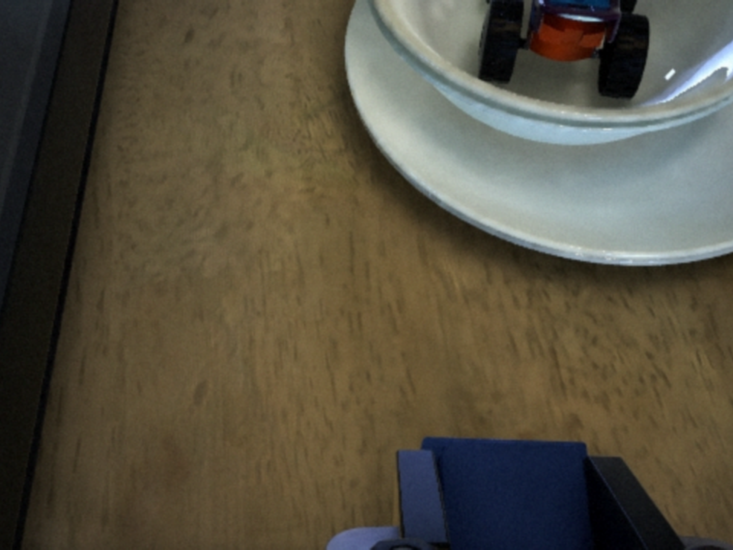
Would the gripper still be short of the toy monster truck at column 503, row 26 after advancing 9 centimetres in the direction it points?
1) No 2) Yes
2

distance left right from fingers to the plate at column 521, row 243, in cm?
2.0 centimetres right

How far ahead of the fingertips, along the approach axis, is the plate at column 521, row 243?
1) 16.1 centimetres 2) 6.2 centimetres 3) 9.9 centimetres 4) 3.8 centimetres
3

